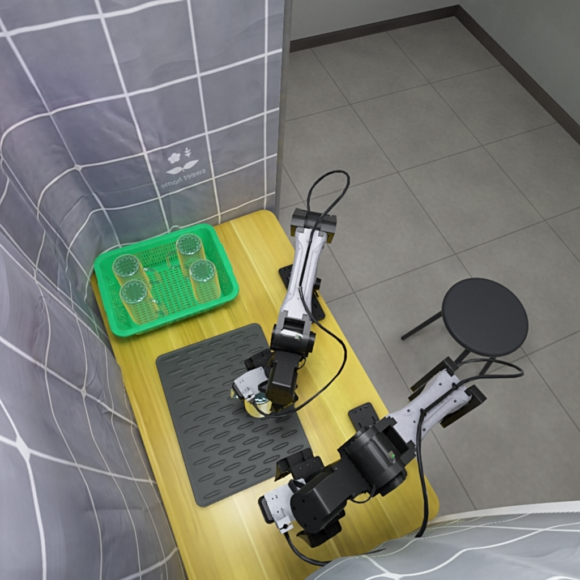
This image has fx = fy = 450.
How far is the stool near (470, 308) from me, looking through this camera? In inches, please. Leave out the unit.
65.2
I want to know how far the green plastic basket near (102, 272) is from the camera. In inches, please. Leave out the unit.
48.1
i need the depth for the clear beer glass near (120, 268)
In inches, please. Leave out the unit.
46.3
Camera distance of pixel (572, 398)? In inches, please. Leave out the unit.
78.7
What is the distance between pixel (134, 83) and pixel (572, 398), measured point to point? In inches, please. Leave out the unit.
83.7
